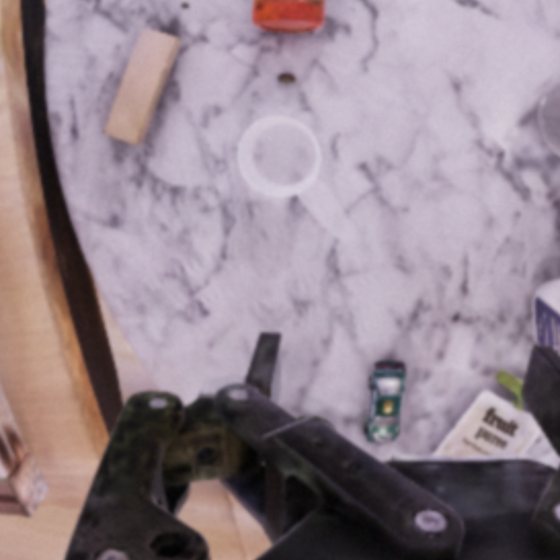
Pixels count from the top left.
**What's the depth to the green toy car at (392, 374)?**
33.6 cm

**What's the depth to the point at (220, 288)?**
33.9 cm

**What's the depth to the translucent plastic scoop at (294, 161)?**
31.0 cm

**What's the depth to the point at (511, 91)?**
28.7 cm

**What's the depth to the point at (429, 156)?**
30.5 cm

**What's the depth to the point at (165, 158)?**
31.6 cm

**What distance separates the point at (421, 302) from the camera?**
33.3 cm

